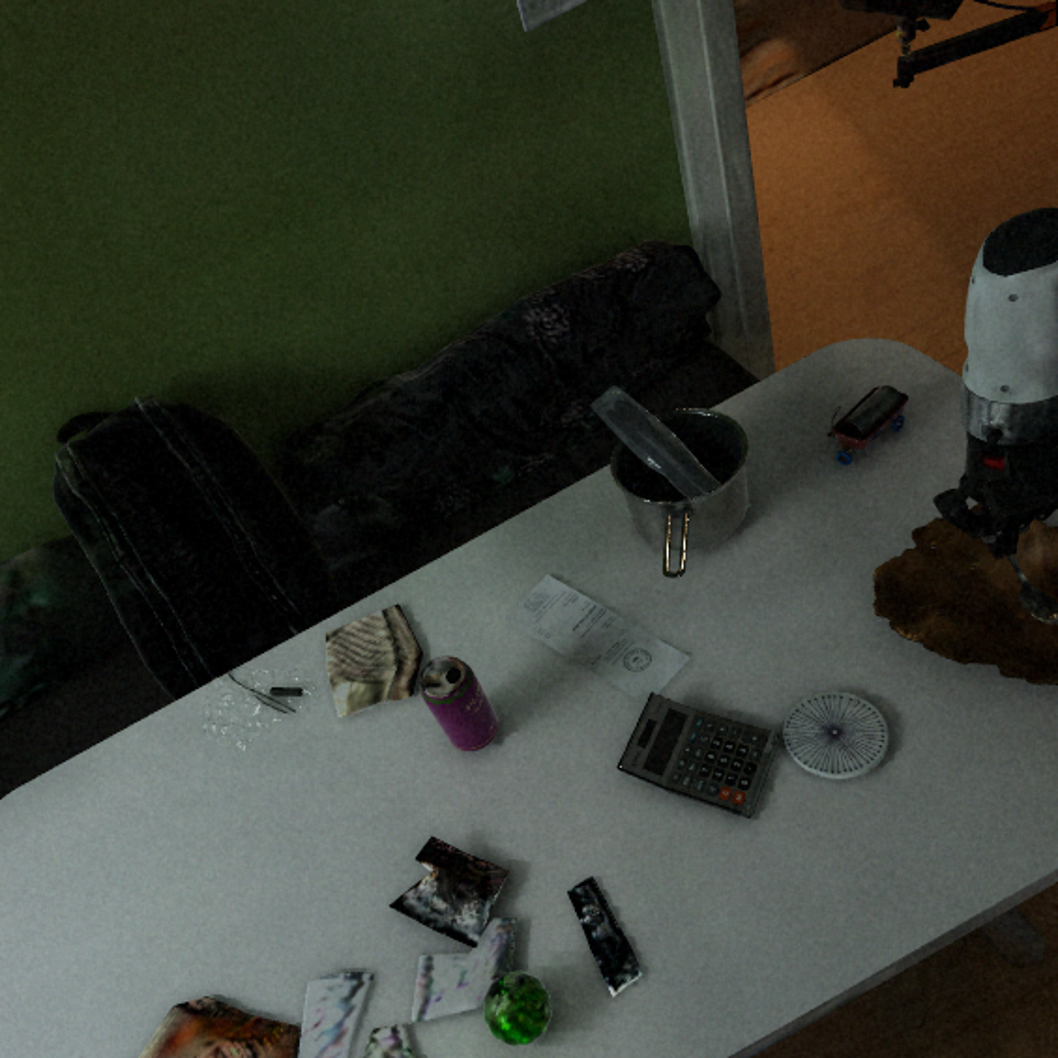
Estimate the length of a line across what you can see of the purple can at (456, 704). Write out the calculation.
True span ≈ 6.4 cm
Endpoints: (434, 717), (482, 690)
Span in pixels = √((482 - 434)² + (717 - 690)²) = 55 px
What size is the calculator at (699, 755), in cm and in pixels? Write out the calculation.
True span ≈ 14.5 cm
Endpoints: (633, 733), (765, 777)
Span in pixels = √((765 - 633)² + (777 - 733)²) = 139 px
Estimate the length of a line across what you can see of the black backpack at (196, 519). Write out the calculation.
True span ≈ 31.6 cm
Endpoints: (98, 574), (273, 477)
Span in pixels = √((273 - 98)² + (574 - 477)²) = 200 px
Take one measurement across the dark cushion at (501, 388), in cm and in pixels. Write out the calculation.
True span ≈ 28.1 cm
Endpoints: (470, 331), (544, 464)
Span in pixels = √((544 - 470)² + (464 - 331)²) = 152 px
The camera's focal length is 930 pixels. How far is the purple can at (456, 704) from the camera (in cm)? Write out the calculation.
Depth = focal length × true span / span in pixels = 930 × 6.4 / 55 = 108.2 cm
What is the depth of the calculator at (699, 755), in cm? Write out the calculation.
Depth = focal length × true span / span in pixels = 930 × 14.5 / 139 = 97.0 cm
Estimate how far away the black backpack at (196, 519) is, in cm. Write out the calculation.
Depth = focal length × true span / span in pixels = 930 × 31.6 / 200 = 146.9 cm
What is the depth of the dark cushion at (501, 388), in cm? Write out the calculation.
Depth = focal length × true span / span in pixels = 930 × 28.1 / 152 = 171.9 cm
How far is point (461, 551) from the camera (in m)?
1.351
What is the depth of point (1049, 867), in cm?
84.2
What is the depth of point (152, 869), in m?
1.169
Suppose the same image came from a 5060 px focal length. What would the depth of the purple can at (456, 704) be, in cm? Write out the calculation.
Depth = focal length × true span / span in pixels = 5060 × 6.4 / 55 = 588.8 cm
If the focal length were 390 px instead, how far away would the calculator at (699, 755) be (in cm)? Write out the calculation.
Depth = focal length × true span / span in pixels = 390 × 14.5 / 139 = 40.7 cm
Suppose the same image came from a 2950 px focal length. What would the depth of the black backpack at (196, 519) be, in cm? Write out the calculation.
Depth = focal length × true span / span in pixels = 2950 × 31.6 / 200 = 466.1 cm
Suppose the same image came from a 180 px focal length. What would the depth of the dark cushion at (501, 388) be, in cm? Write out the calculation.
Depth = focal length × true span / span in pixels = 180 × 28.1 / 152 = 33.3 cm
